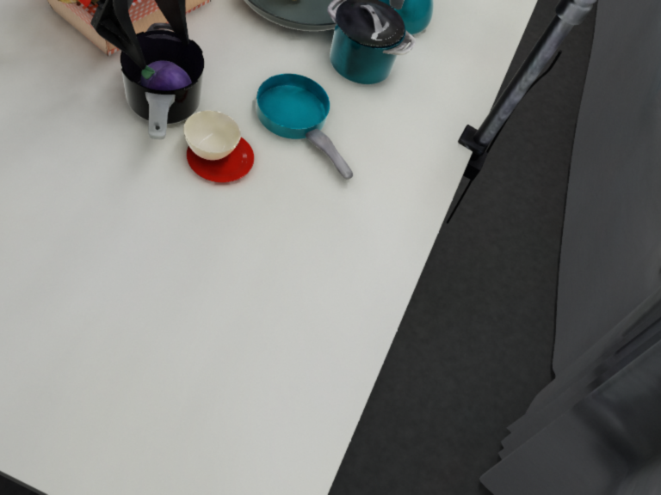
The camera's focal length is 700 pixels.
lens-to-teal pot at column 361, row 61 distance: 110.9 cm
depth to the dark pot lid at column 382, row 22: 110.3 cm
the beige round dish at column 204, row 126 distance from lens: 101.9 cm
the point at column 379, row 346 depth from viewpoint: 90.2 cm
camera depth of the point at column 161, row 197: 96.5 cm
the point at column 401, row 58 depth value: 120.8 cm
